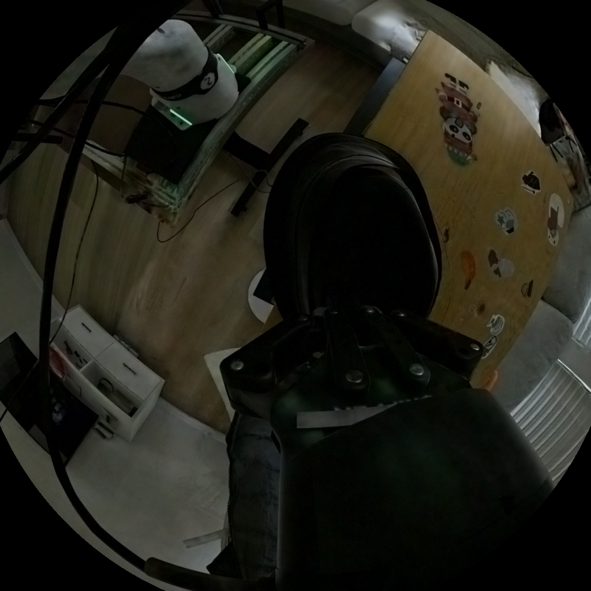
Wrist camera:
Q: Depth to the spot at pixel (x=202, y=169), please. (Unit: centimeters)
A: Roughly 41.9cm.
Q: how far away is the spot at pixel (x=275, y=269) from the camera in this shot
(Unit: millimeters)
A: Roughly 255mm.
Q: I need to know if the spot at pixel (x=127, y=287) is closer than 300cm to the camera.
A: Yes.
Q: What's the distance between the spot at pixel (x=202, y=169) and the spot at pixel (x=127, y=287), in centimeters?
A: Roughly 138.5cm.
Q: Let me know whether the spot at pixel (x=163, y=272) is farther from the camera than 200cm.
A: No.
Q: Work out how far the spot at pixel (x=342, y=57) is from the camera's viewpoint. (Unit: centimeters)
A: Roughly 74.7cm.
